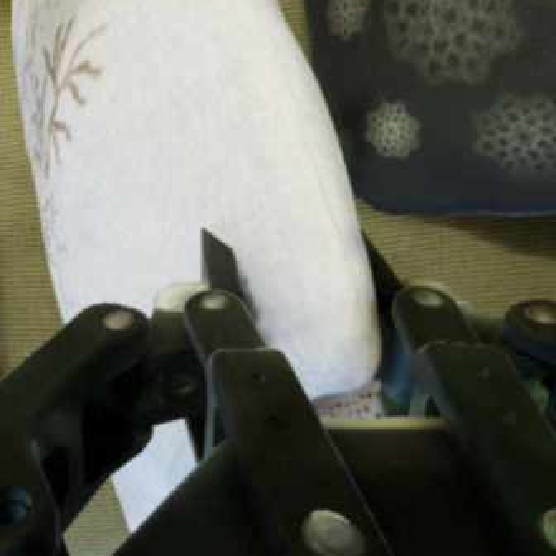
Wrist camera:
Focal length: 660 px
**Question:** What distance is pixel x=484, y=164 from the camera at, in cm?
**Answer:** 54.4 centimeters

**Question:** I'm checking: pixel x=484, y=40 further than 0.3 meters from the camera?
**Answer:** yes

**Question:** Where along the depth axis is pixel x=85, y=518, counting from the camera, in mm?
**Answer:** 639 millimeters

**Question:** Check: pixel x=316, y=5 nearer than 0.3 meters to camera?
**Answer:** no

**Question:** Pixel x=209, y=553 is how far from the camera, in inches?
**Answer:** 3.0 inches

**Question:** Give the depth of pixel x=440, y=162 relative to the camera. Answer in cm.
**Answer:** 56.9 centimeters

